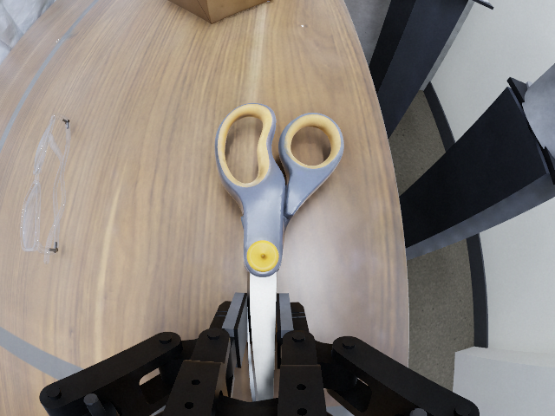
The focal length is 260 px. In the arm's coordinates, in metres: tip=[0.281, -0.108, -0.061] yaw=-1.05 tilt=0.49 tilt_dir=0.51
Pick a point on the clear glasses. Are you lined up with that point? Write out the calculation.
Clear glasses: pixel (31, 198)
Going straight down, the gripper lands at: (264, 311)
Gap right in the image ≈ -0.193 m
Gap up in the image ≈ 0.065 m
Image right, in the arm's axes = (cos(yaw), sin(yaw)) = (cos(-1.05), sin(-1.05)) = (0.498, -0.867)
Image up, in the arm's axes = (-sin(yaw), cos(yaw)) = (0.867, 0.498)
Move = gap right × image right + gap up × image up = -0.193 × (0.498, -0.867) + 0.065 × (0.867, 0.498) = (-0.040, 0.200) m
Goal = tip + move = (0.281, -0.108) + (-0.040, 0.200) = (0.241, 0.092) m
Distance to move = √((-0.040)² + 0.200²) = 0.204 m
Lined up (within 0.02 m)? 0.204 ≥ 0.02, so no
